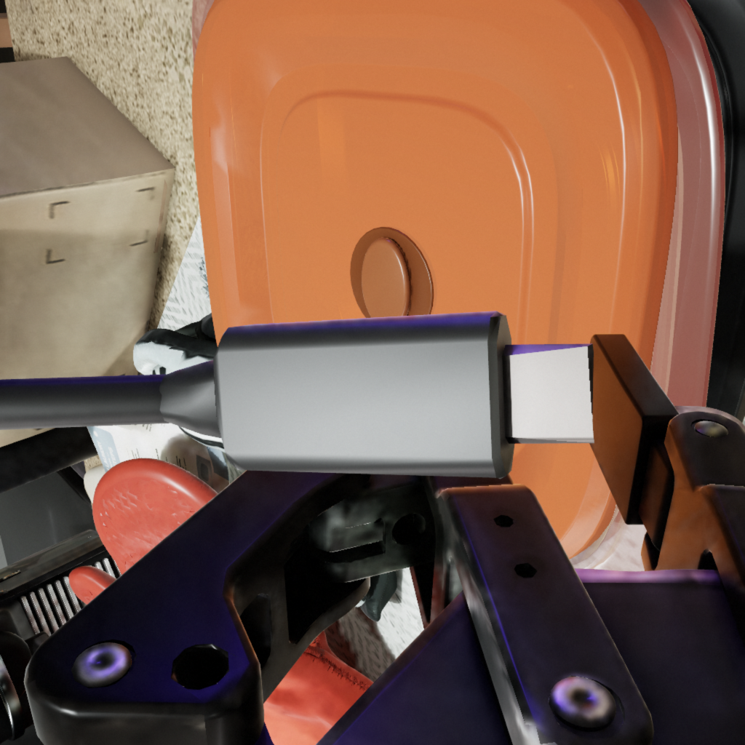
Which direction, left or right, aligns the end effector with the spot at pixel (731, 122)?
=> right
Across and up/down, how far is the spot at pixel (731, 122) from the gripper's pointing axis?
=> right: 0.054 metres, then up: 0.043 metres
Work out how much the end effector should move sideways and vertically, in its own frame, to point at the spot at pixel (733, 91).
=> right: 0.054 metres, then up: 0.050 metres
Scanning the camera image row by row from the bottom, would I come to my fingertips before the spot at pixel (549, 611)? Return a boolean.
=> false
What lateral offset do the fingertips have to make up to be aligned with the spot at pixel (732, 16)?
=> right: 0.051 metres
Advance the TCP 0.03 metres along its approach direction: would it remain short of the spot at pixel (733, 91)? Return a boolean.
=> true
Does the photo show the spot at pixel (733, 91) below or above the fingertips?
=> above
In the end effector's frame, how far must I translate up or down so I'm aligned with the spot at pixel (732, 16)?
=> up: 0.066 metres
